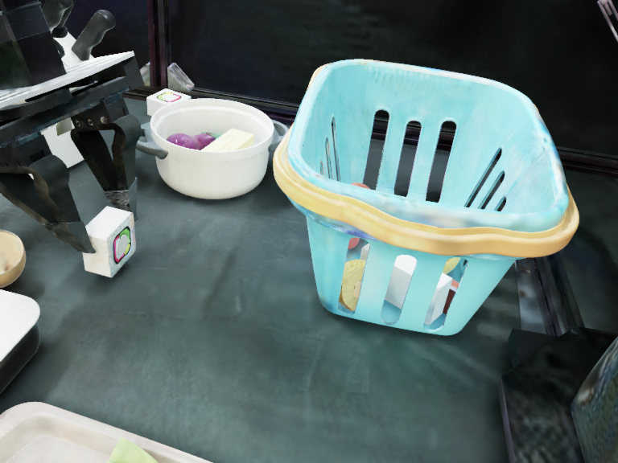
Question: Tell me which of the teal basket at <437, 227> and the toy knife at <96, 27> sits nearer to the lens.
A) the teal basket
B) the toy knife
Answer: A

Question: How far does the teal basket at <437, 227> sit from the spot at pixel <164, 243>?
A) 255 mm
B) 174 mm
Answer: A

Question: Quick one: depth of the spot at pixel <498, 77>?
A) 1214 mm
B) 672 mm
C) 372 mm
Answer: B

